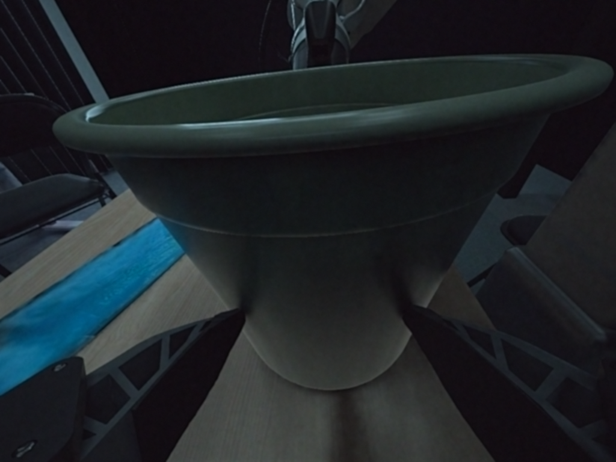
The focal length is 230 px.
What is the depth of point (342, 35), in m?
0.283
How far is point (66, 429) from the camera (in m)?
0.040
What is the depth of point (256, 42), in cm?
121.4
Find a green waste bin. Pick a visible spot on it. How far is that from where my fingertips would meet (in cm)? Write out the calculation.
Where the fingertips would meet: pixel (323, 322), depth ~ 11.5 cm
Green waste bin: pixel (304, 173), depth ~ 4.9 cm
Ahead = object depth - fingertip depth = 4.9 - 11.5 = -6.6 cm
Right of the fingertips ~ -0.9 cm
Down from the fingertips ~ -5.9 cm
Straight-line distance = sqrt(ahead**2 + right**2 + down**2) = sqrt((-6.6)**2 + (-0.9)**2 + (-5.9)**2) = 8.9 cm
